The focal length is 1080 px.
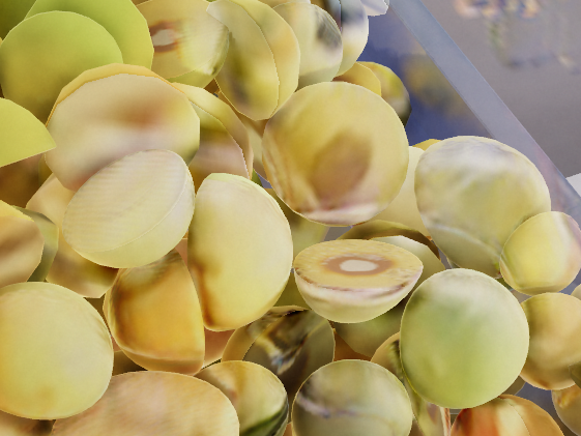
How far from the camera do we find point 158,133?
41.2 centimetres

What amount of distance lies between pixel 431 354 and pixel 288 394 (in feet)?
0.22

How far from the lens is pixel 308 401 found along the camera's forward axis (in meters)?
0.40

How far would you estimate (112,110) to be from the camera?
0.40m

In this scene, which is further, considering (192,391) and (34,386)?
(192,391)

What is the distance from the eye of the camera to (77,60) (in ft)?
1.37

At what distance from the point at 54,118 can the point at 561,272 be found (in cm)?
21.8

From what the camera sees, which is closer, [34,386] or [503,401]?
[34,386]

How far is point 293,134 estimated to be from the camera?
1.595 ft

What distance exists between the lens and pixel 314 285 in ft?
1.35

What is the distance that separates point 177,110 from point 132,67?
0.02 m

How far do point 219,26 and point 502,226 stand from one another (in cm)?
15.1

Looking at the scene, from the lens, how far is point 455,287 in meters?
0.42

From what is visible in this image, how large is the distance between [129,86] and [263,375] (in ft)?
0.38

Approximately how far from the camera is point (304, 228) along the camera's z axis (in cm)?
52.0

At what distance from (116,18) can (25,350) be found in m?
0.16

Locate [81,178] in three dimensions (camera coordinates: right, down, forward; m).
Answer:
(-0.078, -0.015, 0.415)

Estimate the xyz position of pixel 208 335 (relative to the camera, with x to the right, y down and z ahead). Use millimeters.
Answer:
(-33, 48, 445)

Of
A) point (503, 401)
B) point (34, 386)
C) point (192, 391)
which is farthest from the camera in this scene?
point (503, 401)

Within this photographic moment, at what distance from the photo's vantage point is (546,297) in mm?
450

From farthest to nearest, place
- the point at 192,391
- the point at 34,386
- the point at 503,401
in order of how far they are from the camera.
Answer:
the point at 503,401
the point at 192,391
the point at 34,386

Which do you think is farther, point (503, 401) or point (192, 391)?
point (503, 401)

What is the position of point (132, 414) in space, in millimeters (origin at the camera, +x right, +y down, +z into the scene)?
(-53, 67, 370)
